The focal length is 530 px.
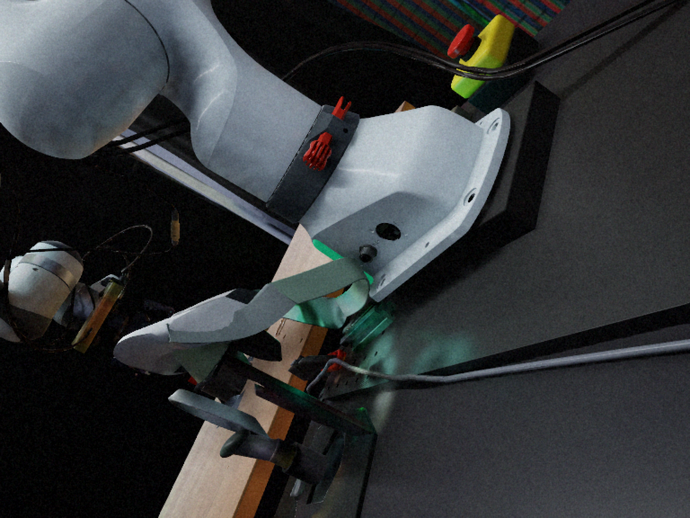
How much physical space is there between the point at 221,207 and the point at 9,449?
88.1 cm

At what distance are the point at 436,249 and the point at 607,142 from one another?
148mm

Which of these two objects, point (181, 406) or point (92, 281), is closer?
point (181, 406)

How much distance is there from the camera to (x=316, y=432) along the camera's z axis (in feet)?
1.986

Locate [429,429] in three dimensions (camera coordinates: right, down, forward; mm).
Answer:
(65, 131, 409)

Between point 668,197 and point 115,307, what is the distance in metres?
0.904

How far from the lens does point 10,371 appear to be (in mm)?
1319

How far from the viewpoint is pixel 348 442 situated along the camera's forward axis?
51.5 centimetres

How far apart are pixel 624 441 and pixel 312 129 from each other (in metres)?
0.347

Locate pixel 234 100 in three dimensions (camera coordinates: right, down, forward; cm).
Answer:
(-9.6, -13.9, 46.4)

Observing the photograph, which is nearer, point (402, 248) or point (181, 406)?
point (402, 248)

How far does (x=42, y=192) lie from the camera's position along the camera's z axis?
5.036 ft

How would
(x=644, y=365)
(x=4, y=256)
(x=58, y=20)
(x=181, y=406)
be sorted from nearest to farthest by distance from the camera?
(x=644, y=365)
(x=58, y=20)
(x=181, y=406)
(x=4, y=256)

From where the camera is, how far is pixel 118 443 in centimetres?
138.1

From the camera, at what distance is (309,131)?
1.585ft

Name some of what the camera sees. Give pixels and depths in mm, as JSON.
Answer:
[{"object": "white curved gadget", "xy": [223, 320], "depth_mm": 446}, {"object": "grey looped handle", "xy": [247, 427], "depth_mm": 528}]

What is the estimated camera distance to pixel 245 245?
1.747 metres

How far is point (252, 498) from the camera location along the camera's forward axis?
2.290 feet
